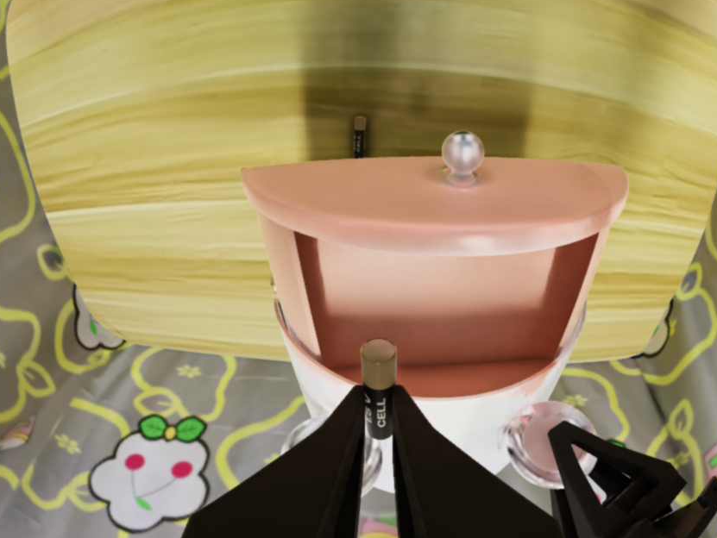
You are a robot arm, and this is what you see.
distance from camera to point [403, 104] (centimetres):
32.0
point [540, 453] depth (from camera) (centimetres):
17.0
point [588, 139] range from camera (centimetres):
31.6
